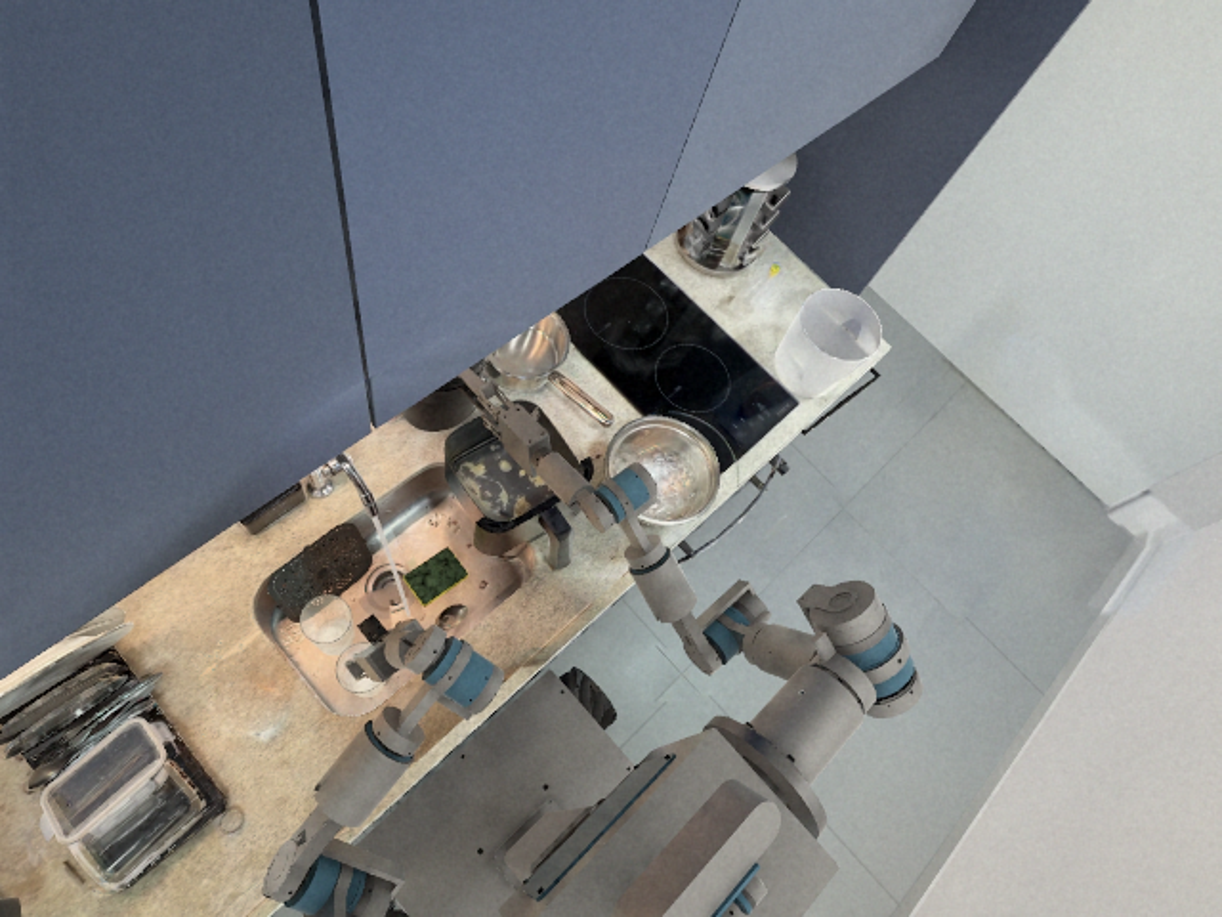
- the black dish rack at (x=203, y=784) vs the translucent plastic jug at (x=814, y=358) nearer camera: black dish rack
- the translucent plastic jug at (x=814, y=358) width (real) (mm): 155
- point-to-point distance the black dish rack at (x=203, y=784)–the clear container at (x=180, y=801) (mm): 64
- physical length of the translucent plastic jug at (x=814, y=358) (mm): 224
